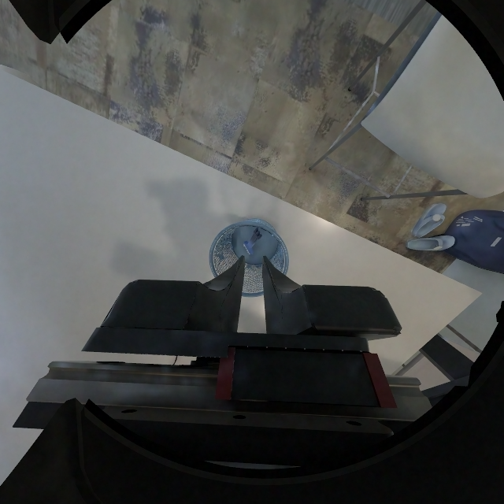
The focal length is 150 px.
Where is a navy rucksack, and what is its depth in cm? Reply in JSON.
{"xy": [478, 230], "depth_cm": 101.7}
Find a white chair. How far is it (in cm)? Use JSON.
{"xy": [447, 130], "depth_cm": 43.6}
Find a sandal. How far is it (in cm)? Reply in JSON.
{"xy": [432, 242], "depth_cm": 114.3}
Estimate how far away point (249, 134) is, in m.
1.10
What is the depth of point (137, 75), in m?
1.06
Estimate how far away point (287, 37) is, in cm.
93.3
